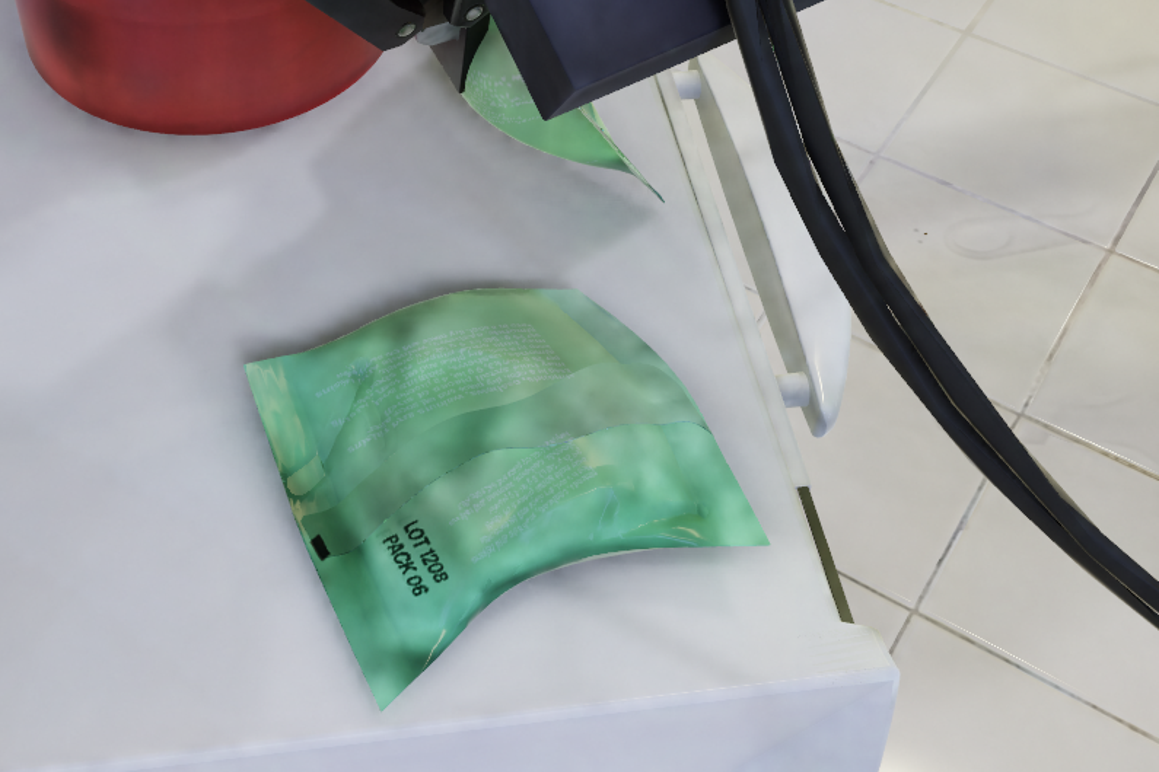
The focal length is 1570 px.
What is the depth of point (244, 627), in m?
0.35
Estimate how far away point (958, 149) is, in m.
0.75
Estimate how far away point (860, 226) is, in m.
0.22
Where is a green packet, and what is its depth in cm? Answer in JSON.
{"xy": [572, 410], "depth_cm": 35.8}
